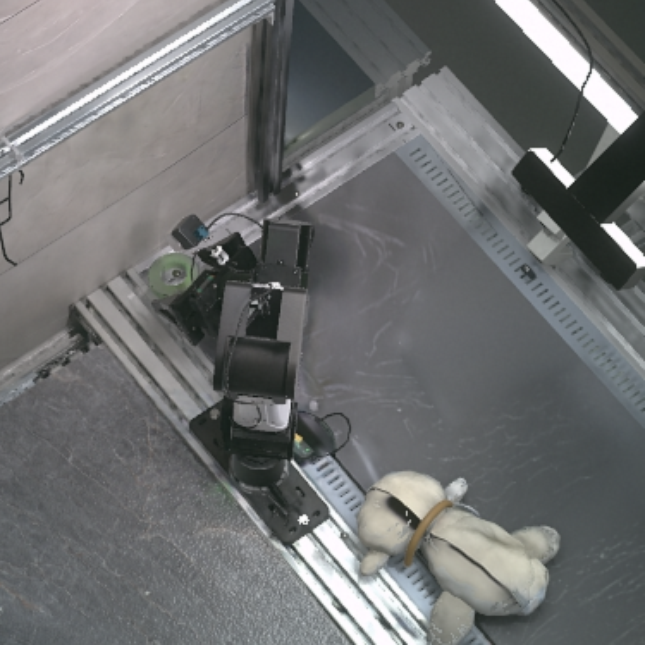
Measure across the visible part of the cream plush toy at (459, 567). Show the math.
Real span ≈ 23.6 cm
Edges: (358, 512), (534, 609)
Span in the image = √((534 − 358)² + (609 − 512)²) = 201 px
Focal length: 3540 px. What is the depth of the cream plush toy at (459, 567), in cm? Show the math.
Depth = focal length × real span ÷ span in the image = 3540 × 23.6 ÷ 201 = 415.6 cm
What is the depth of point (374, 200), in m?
4.45
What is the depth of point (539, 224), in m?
4.44
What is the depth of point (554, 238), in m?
4.34
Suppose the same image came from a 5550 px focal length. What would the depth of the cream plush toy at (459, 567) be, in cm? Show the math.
Depth = focal length × real span ÷ span in the image = 5550 × 23.6 ÷ 201 = 651.6 cm
